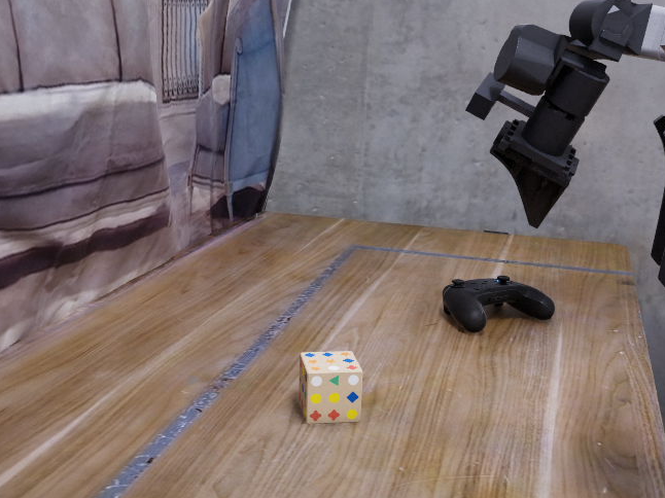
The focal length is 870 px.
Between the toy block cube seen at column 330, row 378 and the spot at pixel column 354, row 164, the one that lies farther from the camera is the spot at pixel column 354, row 164.
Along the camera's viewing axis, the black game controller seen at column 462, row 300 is 117.0 cm out.
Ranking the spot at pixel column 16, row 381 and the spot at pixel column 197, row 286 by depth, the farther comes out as the spot at pixel column 197, row 286.
